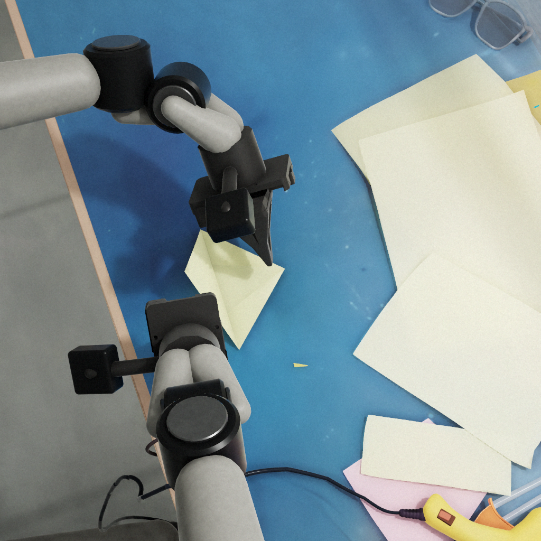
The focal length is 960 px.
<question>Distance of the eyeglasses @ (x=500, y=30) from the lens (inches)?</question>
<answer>46.8 inches</answer>
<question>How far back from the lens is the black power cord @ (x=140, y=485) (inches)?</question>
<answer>40.7 inches</answer>
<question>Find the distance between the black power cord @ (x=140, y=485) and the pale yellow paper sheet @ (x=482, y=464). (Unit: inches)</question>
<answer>14.2 inches</answer>
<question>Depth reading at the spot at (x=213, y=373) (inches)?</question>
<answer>31.9 inches</answer>
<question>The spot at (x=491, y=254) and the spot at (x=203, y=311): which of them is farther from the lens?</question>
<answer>the spot at (x=491, y=254)</answer>
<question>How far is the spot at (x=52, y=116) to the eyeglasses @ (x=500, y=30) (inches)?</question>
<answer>23.2 inches</answer>
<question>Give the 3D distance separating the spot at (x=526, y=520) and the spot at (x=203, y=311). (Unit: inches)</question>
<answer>14.7 inches</answer>
